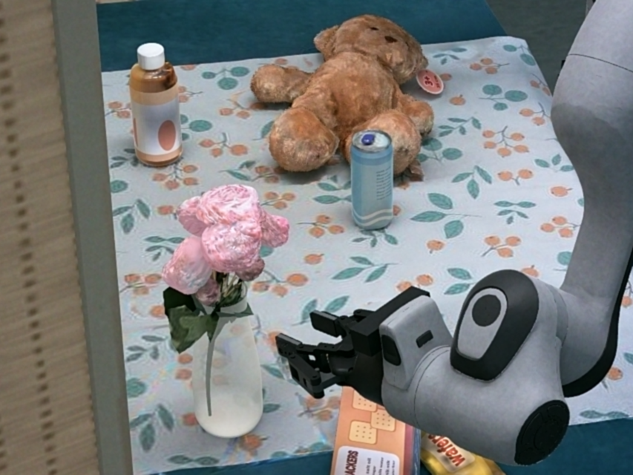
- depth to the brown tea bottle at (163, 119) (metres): 2.4
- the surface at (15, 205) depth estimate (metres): 1.3
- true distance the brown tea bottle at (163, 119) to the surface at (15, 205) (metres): 1.1
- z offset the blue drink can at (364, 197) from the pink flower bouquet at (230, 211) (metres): 0.5
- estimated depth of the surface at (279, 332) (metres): 2.1
